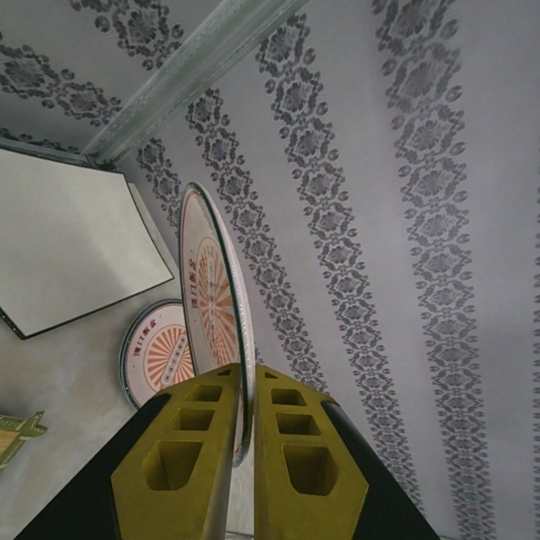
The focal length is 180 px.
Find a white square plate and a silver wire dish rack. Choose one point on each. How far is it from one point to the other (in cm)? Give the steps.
White square plate: pixel (56, 258), depth ~ 23.1 cm
Silver wire dish rack: pixel (243, 537), depth ~ 28.5 cm
Difference across the image ~ 49.7 cm
Depth difference = 28.5 - 23.1 = 5.4 cm
Straight-line distance = sqrt(difference across the image**2 + depth difference**2) = sqrt(49.7**2 + 5.4**2) = 50.0 cm
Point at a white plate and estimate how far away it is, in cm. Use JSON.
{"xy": [221, 338], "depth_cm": 13.2}
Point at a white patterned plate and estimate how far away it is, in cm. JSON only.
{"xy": [119, 363], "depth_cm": 24.8}
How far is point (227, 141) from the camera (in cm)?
29.7
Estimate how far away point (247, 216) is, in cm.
33.5
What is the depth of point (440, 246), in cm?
27.0
